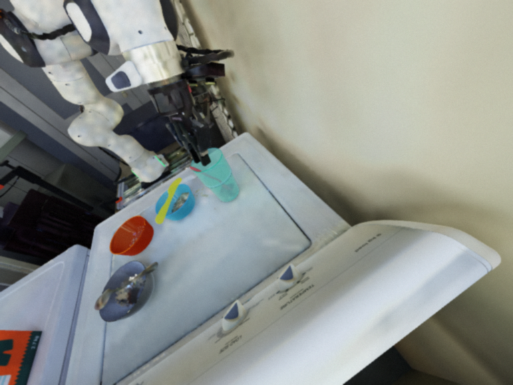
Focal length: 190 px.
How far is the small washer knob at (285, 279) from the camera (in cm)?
28.1
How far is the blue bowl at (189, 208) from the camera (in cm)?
57.0
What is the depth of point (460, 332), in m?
0.367
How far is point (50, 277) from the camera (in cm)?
61.8
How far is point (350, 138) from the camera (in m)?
0.326
